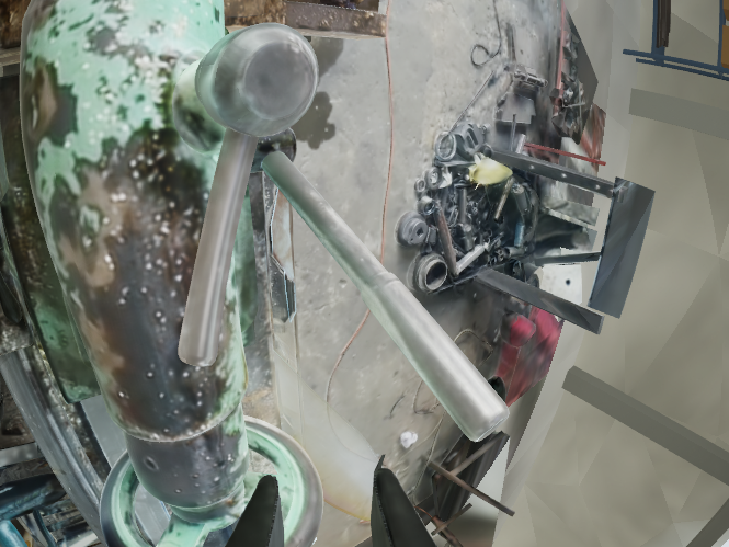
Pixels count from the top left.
Check which of point (452,414) and point (407,503) is farther from the camera.
Answer:
point (452,414)
Check which of point (216,293) and point (161,319) is farther from the camera.
Answer:
point (161,319)
Tell me how far into the scene point (230,105) sits, measured from the camera.
Answer:
0.076 meters
In three-dimensional space, how far apart are point (25,83) and point (230,105)?
Answer:
0.062 meters
